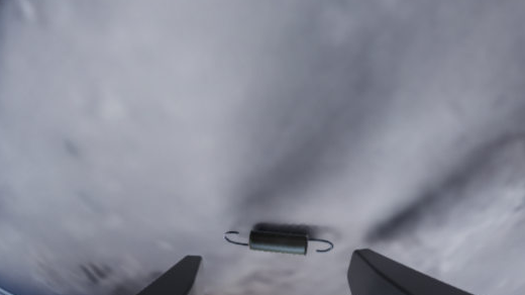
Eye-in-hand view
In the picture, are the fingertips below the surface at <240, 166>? Yes.
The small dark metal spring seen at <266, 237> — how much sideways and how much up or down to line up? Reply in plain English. 0.003 m to the left and 0.005 m up in the gripper frame.
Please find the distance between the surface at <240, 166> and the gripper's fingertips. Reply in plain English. About 0.028 m from the surface at <240, 166>.
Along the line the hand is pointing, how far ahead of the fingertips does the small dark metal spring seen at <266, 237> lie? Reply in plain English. 0.005 m.
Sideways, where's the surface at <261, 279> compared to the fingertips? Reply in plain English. Something like 0.003 m to the left.
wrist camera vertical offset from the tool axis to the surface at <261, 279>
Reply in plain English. Jog 0.019 m down.
